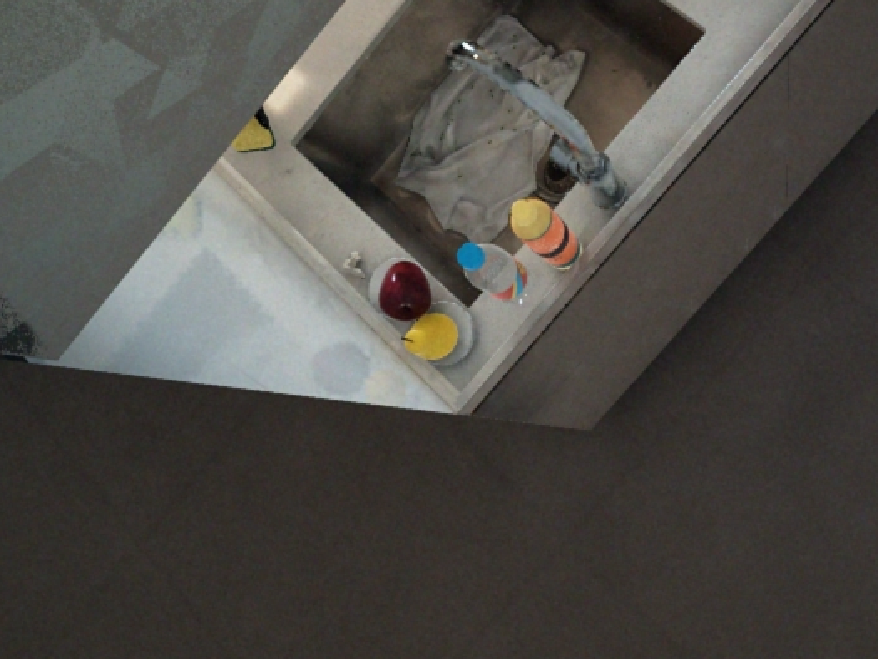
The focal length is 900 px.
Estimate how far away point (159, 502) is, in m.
2.344
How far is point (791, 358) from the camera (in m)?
1.923
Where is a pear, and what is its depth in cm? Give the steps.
Location: (435, 330)
Opposite edges: (416, 322), (448, 353)
Size in the image = sqrt((448 - 416)^2 + (353 - 322)^2) = 45 px
Actual size: about 6.0 cm
Depth = focal length * actual size / size in the image = 900 * 6.0 / 45 = 120.0 cm
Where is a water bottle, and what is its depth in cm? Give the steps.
Location: (510, 290)
Opposite edges: (490, 294), (512, 256)
Size in the image = sqrt((512 - 490)^2 + (294 - 256)^2) = 44 px
Actual size: about 5.6 cm
Depth = focal length * actual size / size in the image = 900 * 5.6 / 44 = 114.5 cm
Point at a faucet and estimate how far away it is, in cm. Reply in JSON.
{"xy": [604, 194], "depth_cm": 116.6}
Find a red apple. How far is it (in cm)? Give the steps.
Location: (403, 300)
Opposite edges: (405, 260), (405, 322)
Size in the image = 322 - 260 = 62 px
Actual size: about 8.5 cm
Depth = focal length * actual size / size in the image = 900 * 8.5 / 62 = 123.4 cm
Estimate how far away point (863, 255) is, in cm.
190.6
